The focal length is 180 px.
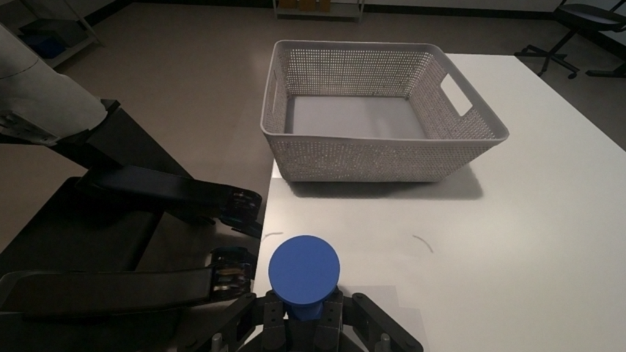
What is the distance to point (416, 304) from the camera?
245 millimetres

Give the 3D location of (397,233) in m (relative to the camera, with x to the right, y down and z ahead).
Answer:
(0.137, 0.094, 0.295)

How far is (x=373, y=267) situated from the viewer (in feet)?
0.88

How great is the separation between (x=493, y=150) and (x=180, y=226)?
1366mm

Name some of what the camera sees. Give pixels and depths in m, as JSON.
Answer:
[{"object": "grey container", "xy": [395, 121], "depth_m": 0.431}]

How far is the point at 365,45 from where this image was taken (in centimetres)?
38.5

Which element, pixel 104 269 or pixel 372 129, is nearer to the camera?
pixel 372 129

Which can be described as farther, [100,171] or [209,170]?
[209,170]

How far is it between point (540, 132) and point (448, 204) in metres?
0.35

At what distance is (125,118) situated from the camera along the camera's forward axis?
554 mm

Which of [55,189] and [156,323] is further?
[55,189]

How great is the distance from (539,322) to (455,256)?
0.367 ft

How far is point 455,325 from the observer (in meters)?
0.23

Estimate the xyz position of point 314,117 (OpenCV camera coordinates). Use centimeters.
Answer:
(0.4, -14.1, 43.4)

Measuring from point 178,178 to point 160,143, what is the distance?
1124 mm

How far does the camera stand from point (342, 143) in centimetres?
24.4

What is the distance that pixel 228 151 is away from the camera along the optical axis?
1340mm

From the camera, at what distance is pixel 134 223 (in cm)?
60.0
